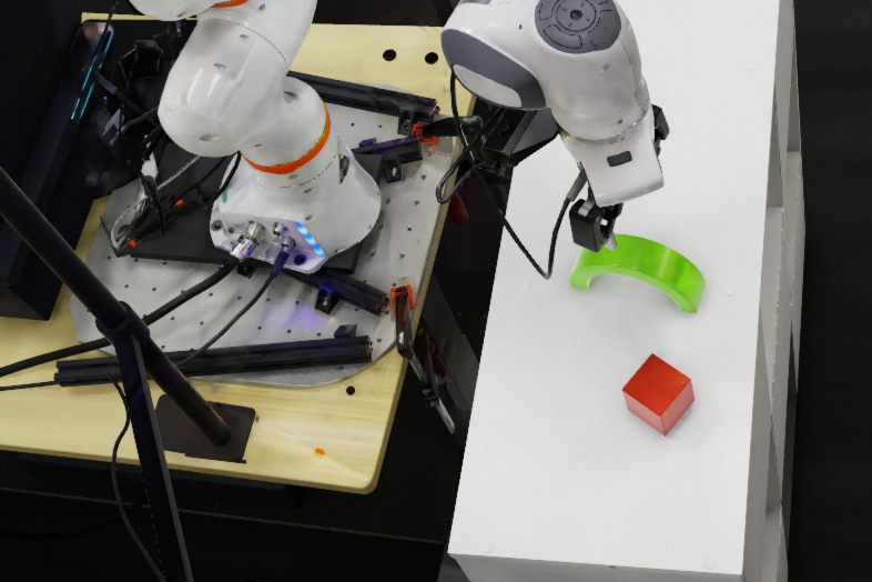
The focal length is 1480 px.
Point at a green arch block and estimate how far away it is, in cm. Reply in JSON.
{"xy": [656, 271], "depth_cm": 155.6}
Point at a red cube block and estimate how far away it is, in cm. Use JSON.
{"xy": [648, 387], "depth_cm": 150.0}
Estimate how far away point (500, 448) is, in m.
1.546
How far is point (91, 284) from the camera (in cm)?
146.8
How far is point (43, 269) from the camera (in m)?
1.902
